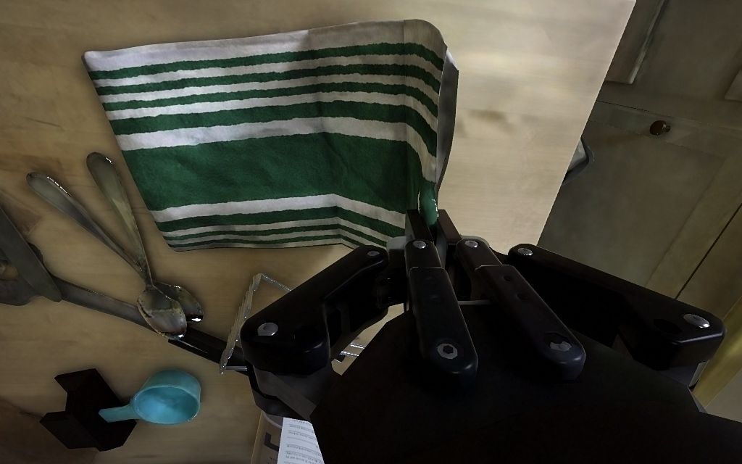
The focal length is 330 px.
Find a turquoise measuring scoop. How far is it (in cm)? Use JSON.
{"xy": [175, 404], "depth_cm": 41.4}
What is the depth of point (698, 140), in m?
0.568
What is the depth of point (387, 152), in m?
0.241
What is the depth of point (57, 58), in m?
0.237
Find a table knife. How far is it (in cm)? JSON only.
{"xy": [19, 246], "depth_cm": 29.6}
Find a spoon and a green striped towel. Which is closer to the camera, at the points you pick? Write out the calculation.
Spoon: at (41, 188), depth ~ 27.3 cm
Green striped towel: at (353, 101), depth ~ 24.1 cm
Depths: 24.1 < 27.3
Closer: green striped towel
